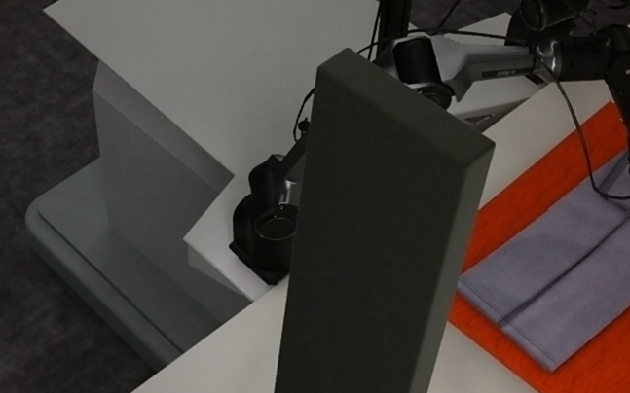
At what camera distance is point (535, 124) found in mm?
2119

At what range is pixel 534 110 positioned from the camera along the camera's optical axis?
2137mm

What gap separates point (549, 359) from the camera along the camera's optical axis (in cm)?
174.1

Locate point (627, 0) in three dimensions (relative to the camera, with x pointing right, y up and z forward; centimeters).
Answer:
(77.9, 49.0, 340.3)

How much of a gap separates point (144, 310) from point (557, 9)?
1.020 m

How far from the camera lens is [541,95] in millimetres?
2158

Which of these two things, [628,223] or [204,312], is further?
[204,312]

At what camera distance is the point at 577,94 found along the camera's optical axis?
216.2 centimetres

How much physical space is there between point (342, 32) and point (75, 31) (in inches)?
17.71

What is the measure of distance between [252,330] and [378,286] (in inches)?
33.51

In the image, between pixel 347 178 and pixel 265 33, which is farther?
pixel 265 33

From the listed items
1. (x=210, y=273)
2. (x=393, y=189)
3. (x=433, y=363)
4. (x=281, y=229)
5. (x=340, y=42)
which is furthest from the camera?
(x=340, y=42)

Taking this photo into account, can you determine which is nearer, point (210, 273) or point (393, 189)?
point (393, 189)

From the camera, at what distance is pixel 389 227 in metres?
0.972

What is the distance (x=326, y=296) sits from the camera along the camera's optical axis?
1.077 m

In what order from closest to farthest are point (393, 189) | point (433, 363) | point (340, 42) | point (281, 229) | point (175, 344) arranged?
point (393, 189)
point (433, 363)
point (281, 229)
point (340, 42)
point (175, 344)

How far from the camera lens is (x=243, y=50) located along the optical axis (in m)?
2.223

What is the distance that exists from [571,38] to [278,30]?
0.704 metres

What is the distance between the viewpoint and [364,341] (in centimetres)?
107.2

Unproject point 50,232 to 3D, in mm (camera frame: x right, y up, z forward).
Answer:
(-548, -74, 2749)

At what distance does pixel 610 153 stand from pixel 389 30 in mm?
370

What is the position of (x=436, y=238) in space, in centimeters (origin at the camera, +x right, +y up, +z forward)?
(8.4, -2.9, 94.2)

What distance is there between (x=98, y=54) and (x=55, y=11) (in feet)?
0.444
